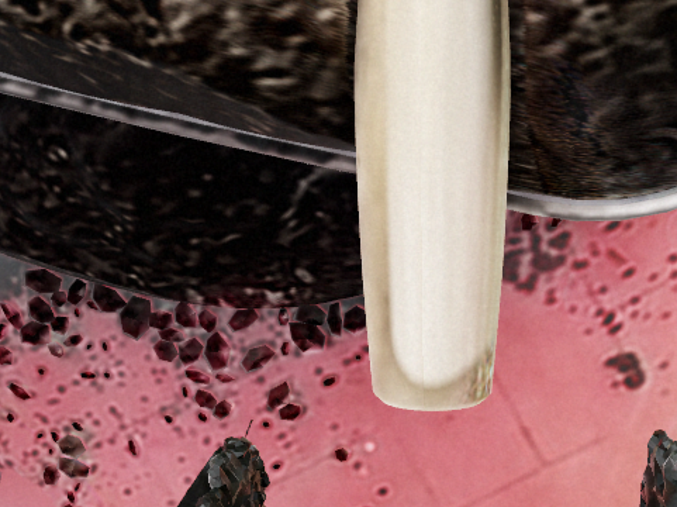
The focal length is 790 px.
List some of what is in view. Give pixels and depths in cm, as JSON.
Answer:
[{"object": "trowel", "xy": [420, 100], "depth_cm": 15.3}]

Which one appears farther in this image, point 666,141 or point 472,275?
point 666,141

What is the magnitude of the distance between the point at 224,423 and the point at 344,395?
46 millimetres

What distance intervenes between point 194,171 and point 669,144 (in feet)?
0.466

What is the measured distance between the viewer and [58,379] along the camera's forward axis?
0.988ft

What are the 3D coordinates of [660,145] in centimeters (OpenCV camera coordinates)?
(8.0, -2.7, 19.1)

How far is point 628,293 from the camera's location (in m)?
0.274

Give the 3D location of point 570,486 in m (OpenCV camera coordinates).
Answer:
(0.088, 0.088, 0.291)

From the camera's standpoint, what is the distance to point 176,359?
0.295 m

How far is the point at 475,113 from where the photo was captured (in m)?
0.153

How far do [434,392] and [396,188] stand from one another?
4.2 cm

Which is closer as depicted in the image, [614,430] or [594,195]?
[594,195]

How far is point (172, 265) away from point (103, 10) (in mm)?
126

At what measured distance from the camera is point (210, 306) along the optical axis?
11.42 inches

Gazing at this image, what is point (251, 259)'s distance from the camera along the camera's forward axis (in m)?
0.278

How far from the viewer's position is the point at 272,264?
0.916ft

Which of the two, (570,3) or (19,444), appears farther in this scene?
(19,444)

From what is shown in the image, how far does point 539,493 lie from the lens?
0.959ft
